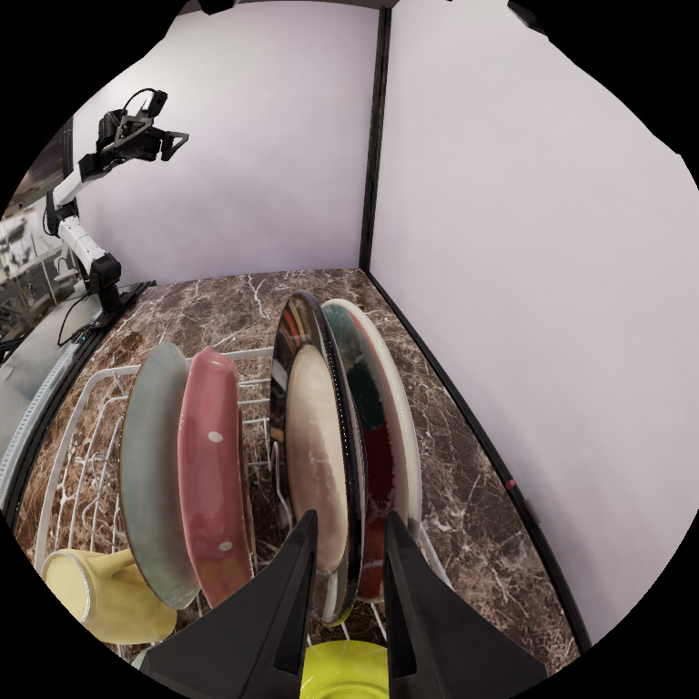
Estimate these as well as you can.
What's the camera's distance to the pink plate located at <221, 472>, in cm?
9.5 centimetres.

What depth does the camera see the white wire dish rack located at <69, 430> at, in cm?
14.5 centimetres.

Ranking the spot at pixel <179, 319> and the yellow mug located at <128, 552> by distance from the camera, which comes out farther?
The spot at pixel <179, 319>.

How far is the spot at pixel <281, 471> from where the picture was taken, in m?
0.240 metres.

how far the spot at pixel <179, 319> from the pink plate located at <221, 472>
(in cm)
55.1 centimetres.

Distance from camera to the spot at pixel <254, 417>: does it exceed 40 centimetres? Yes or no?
No.

